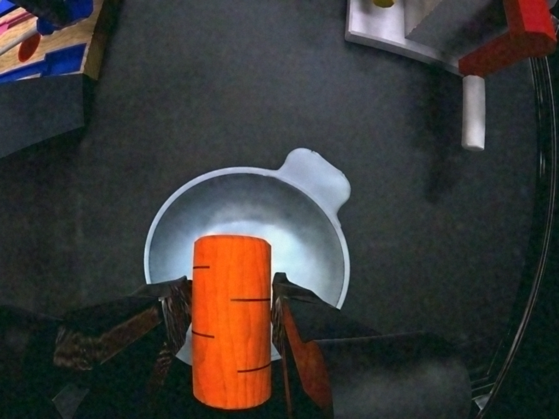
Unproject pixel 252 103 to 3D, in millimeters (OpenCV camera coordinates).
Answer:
(-19, -76, 186)

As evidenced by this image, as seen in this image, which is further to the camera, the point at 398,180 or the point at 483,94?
the point at 398,180

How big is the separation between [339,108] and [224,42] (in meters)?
0.102

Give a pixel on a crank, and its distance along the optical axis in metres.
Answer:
(528, 41), 0.076 metres

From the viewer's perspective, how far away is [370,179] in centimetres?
19.3

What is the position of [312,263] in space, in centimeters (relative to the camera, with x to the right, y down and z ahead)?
(2.3, 3.8, 19.0)

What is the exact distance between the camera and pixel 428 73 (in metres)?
0.183

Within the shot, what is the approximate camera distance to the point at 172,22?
0.576 ft

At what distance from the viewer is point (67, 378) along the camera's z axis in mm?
165

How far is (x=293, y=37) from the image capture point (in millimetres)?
180

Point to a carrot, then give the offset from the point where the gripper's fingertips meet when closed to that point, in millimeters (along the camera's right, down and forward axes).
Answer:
(236, 276), offset (4, -12, -20)

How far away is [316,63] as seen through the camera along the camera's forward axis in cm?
18.2

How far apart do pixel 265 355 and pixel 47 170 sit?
0.249 m

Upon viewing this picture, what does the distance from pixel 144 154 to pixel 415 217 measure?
0.703ft

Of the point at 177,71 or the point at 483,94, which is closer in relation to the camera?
the point at 483,94

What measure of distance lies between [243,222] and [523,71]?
32.4 cm

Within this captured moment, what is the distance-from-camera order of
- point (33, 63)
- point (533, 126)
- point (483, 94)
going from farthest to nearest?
point (533, 126)
point (33, 63)
point (483, 94)

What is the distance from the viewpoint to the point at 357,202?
195 mm

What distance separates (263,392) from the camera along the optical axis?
0.076 metres
